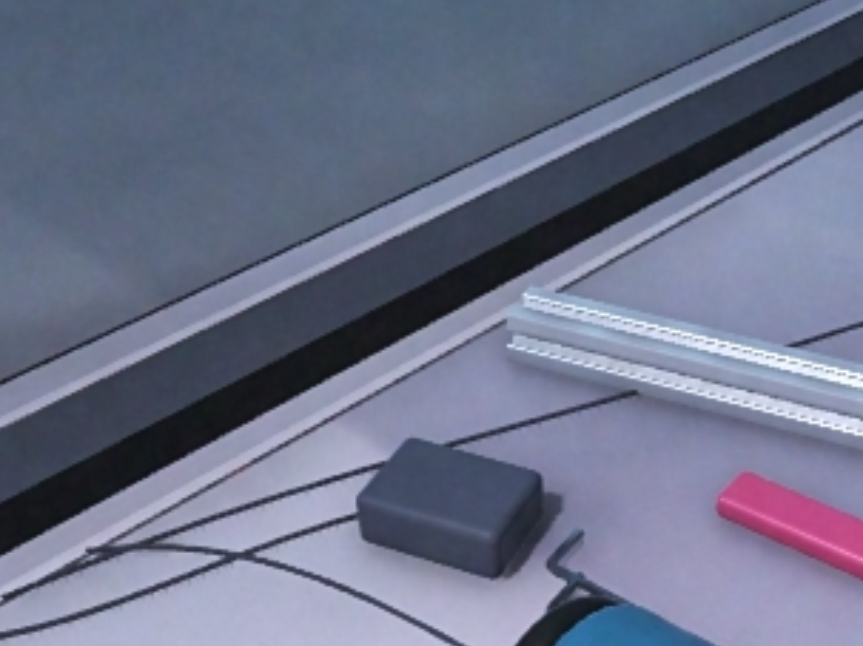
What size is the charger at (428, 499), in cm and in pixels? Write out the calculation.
True size ~ 7.5 cm
Edges: (367, 481), (532, 531)
Size in pixels = sqrt((532 - 367)**2 + (531 - 481)**2) = 172 px
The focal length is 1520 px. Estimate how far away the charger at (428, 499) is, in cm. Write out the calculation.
Distance from the camera = focal length * true size / size in pixels = 1520 * 7.5 / 172 = 66.3 cm
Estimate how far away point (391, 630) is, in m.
0.633
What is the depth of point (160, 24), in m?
1.126
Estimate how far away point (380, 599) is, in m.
0.647
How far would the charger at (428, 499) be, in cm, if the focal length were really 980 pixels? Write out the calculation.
Distance from the camera = focal length * true size / size in pixels = 980 * 7.5 / 172 = 42.7 cm
